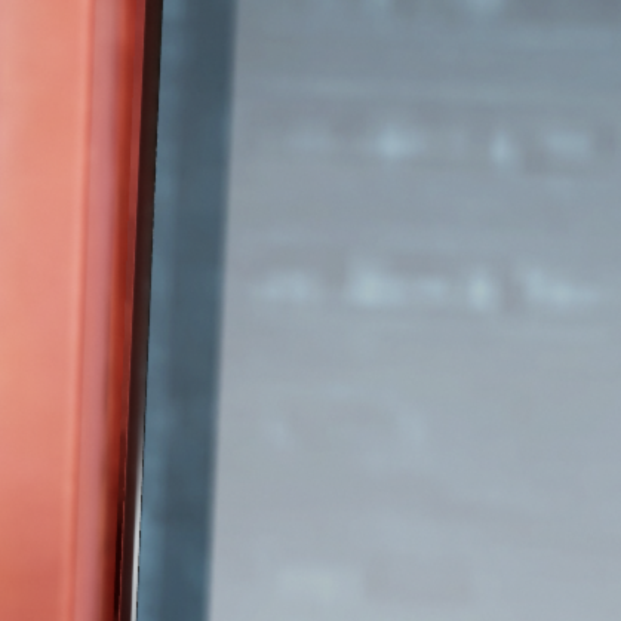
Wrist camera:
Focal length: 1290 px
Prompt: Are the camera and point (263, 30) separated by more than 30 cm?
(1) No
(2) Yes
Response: 1

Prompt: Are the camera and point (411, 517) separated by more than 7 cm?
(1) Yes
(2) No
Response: 1

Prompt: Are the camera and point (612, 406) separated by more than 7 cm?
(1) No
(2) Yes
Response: 2

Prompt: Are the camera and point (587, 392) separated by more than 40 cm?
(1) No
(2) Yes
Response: 1

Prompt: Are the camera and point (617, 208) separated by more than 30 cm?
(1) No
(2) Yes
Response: 1

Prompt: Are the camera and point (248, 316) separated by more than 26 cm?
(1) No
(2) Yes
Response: 1

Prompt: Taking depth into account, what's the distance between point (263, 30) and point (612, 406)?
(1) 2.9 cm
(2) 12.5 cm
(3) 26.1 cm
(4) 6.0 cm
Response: 4

